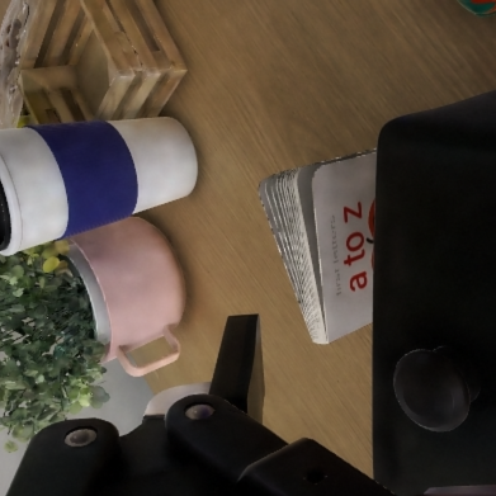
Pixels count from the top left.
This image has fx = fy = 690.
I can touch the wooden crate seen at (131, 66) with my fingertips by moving 163 millimetres left, 23 millimetres up and 378 millimetres forward.
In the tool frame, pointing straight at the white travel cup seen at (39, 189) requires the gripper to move down.
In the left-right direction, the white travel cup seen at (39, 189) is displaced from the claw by 215 millimetres left.
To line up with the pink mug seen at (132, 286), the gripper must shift left.
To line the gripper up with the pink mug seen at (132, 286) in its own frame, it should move 181 millimetres left and 154 millimetres down.
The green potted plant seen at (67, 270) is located 442 millimetres from the end effector's fingertips.
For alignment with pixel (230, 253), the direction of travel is left.
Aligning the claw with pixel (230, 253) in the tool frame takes 96 millimetres left and 123 millimetres down.
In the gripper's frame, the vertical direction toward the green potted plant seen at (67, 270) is down.
